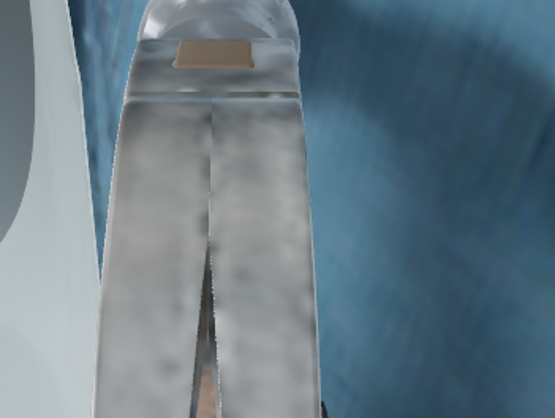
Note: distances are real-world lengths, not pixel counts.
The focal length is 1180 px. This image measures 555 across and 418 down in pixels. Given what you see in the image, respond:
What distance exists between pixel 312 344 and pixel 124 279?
0.063 feet

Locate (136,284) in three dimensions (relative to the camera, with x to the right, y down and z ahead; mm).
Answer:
(-14, 7, 113)

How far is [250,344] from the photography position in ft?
0.364

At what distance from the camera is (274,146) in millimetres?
124

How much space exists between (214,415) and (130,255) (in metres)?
0.036

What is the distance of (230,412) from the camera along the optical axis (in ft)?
0.357

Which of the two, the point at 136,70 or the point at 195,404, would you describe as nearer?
the point at 195,404

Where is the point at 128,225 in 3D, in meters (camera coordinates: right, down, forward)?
(-0.015, 0.002, 0.117)

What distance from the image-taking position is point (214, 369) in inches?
4.47

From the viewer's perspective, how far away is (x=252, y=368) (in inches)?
4.34

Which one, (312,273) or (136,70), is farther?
(136,70)

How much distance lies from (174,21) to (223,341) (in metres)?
0.069

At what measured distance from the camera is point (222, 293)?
113mm

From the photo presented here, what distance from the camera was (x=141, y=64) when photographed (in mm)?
137

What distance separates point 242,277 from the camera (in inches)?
4.49

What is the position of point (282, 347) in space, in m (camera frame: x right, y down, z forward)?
(0.000, 0.013, 0.111)

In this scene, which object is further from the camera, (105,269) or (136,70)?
(136,70)

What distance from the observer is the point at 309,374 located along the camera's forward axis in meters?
0.110

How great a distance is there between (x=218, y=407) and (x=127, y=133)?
3.2 centimetres
